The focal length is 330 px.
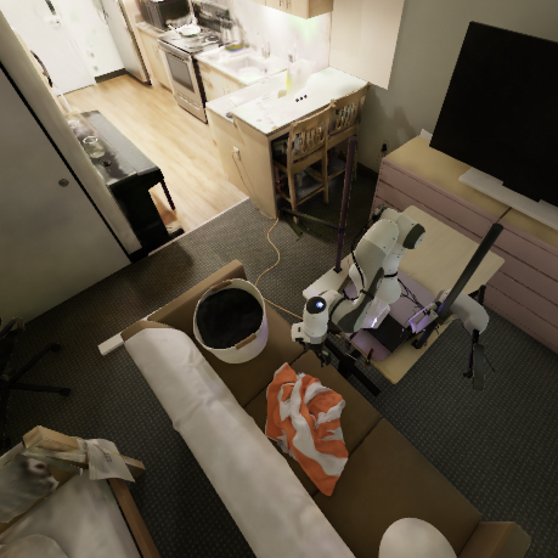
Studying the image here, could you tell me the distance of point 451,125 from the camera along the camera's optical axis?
7.188 feet

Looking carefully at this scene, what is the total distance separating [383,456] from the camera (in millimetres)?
1683

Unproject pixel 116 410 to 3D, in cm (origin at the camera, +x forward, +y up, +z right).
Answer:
(234.2, -87.1, -108.2)

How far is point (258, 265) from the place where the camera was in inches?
116.80

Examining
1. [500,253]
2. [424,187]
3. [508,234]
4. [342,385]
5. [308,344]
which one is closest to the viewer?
[308,344]

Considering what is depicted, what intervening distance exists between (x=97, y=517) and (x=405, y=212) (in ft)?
7.607

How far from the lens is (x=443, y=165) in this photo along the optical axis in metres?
2.421

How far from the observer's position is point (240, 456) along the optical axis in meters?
1.379

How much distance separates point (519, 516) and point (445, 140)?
2.381 m

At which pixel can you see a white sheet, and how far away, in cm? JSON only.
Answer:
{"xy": [286, 511], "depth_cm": 128.8}

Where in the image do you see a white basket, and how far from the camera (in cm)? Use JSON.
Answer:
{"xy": [227, 355], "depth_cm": 181.1}

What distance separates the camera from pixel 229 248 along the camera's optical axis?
3.106 metres

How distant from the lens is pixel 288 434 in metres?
1.661

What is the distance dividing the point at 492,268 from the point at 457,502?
49.34 inches

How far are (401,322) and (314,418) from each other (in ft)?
2.213

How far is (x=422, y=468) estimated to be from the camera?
1.634 m

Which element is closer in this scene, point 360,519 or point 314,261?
point 360,519

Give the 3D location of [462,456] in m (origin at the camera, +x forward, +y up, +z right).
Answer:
(2.016, -1.075, 1.132)

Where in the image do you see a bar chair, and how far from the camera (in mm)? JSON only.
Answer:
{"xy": [310, 150], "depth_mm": 2726}

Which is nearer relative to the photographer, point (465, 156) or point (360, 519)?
point (360, 519)
